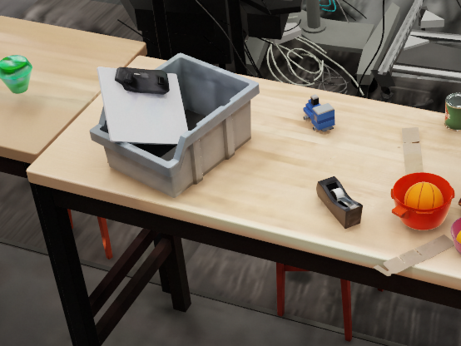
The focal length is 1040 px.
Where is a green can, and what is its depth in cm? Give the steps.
Location: (455, 116)
Opposite edges: (457, 131), (458, 93)
Size in pixels = √((458 − 457)² + (131 − 93)²) = 38 px
Actual size ≈ 10.0 cm
Depth = focal length × actual size / size in pixels = 1040 × 10.0 / 38 = 273.7 cm
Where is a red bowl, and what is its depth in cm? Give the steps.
Location: (399, 190)
Opposite edges: (392, 188), (448, 211)
Size in pixels = √((448 − 392)² + (211 − 188)²) = 61 px
Actual size ≈ 14.0 cm
Depth = focal length × actual size / size in pixels = 1040 × 14.0 / 61 = 238.7 cm
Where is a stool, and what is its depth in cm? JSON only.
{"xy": [344, 297], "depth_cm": 340.2}
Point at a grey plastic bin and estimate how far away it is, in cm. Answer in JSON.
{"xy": [235, 91], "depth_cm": 267.5}
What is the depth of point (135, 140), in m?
2.572
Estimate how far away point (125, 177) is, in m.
2.639
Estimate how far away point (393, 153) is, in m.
2.645
